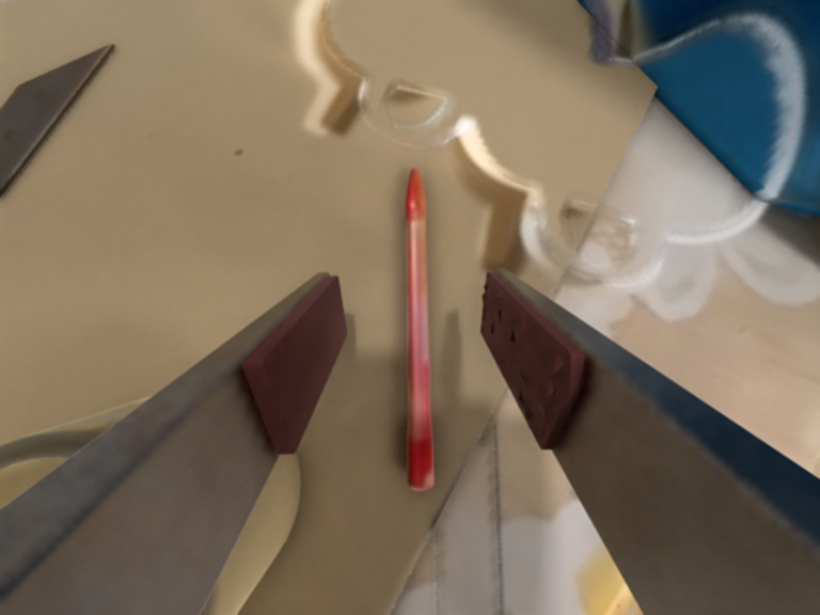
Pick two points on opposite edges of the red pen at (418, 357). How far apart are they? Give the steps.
True span ~ 14.7 cm
Opposite edges: (417, 167), (420, 491)
Apparent span = sqrt((420 - 417)**2 + (491 - 167)**2) = 324 px
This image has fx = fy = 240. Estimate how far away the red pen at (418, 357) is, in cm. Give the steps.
Depth = focal length * true span / apparent span = 240 * 14.7 / 324 = 10.9 cm
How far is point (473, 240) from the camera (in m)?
0.124
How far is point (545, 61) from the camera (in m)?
0.133
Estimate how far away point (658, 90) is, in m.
0.132
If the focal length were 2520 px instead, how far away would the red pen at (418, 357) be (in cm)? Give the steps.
Depth = focal length * true span / apparent span = 2520 * 14.7 / 324 = 114.3 cm
